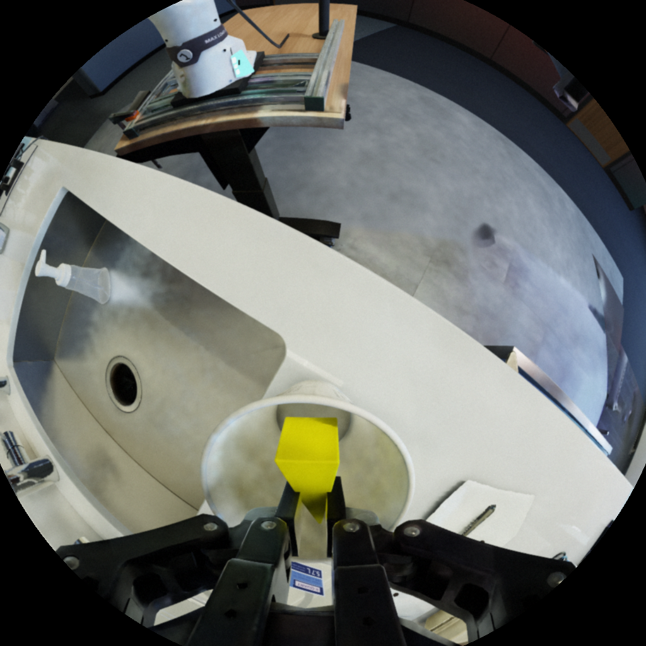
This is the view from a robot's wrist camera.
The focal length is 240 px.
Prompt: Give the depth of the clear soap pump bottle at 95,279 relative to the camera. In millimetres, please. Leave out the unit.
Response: 321

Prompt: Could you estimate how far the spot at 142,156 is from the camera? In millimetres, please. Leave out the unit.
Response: 440

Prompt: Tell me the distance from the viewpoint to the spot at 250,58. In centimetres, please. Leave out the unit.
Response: 29.8

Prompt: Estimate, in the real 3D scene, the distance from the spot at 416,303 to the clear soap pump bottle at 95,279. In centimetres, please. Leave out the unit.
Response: 54.2

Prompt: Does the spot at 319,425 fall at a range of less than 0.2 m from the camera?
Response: Yes

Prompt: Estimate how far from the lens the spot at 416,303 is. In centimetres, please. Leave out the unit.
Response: 19.7

